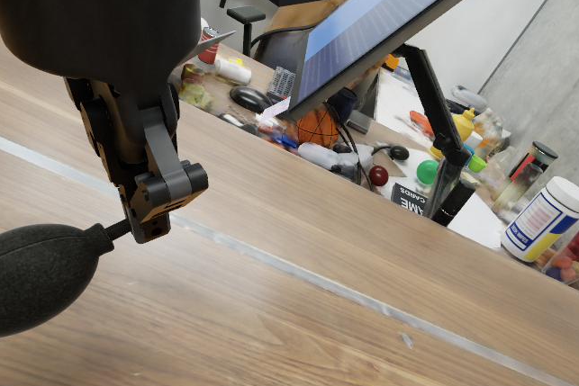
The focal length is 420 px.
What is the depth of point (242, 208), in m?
0.540
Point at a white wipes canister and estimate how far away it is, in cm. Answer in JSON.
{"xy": [525, 240], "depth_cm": 105.5}
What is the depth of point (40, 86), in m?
0.557
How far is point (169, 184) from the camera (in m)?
0.168
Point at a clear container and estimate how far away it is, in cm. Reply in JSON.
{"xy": [567, 271], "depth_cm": 101.3}
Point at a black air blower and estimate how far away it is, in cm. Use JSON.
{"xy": [32, 278], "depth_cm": 21.0}
